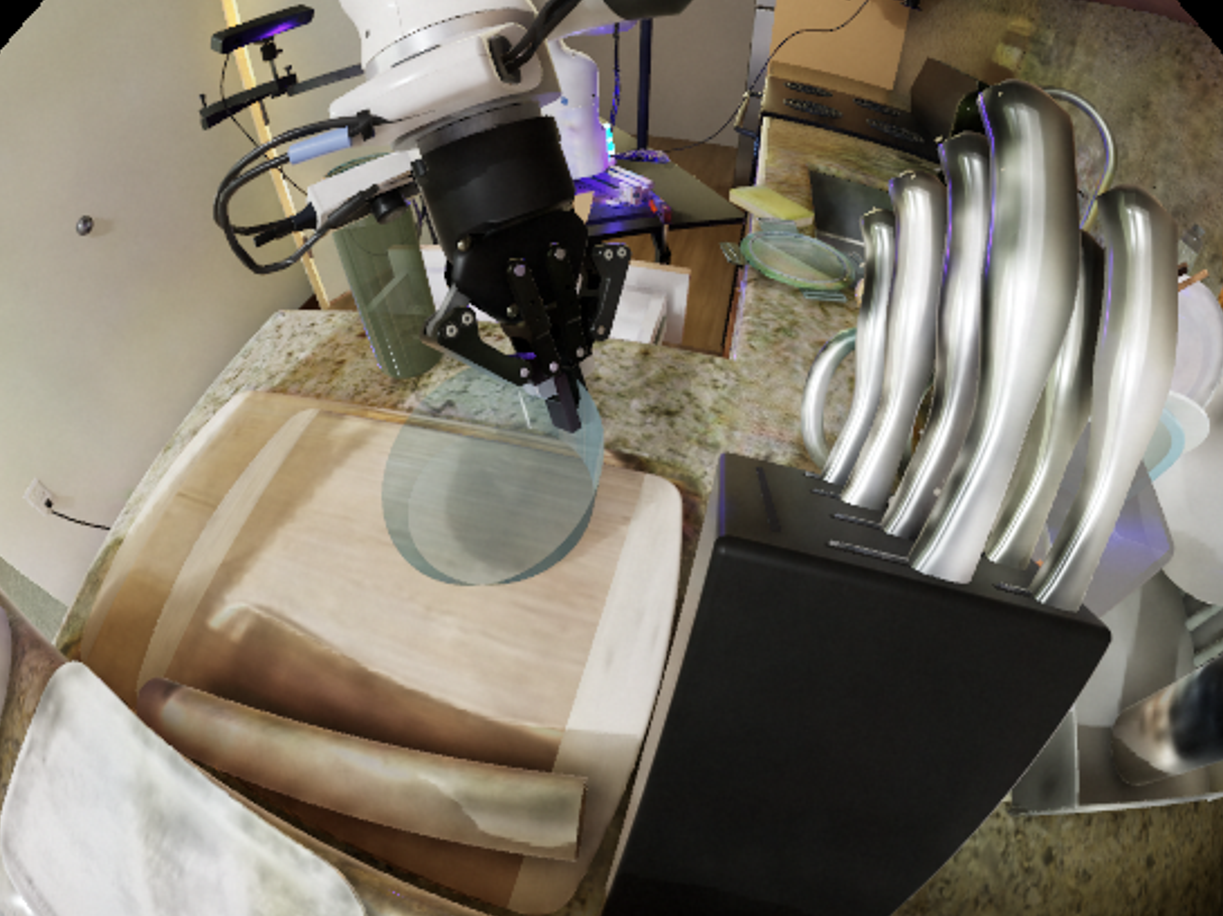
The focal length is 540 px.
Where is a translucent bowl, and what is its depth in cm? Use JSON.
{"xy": [456, 508], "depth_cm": 32.2}
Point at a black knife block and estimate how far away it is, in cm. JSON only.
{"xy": [815, 685], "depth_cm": 13.0}
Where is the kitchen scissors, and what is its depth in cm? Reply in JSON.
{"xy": [817, 441], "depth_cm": 22.9}
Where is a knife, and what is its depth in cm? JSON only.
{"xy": [1026, 306], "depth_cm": 9.0}
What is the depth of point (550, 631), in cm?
30.5
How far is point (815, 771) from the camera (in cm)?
14.2
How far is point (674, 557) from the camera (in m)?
0.331
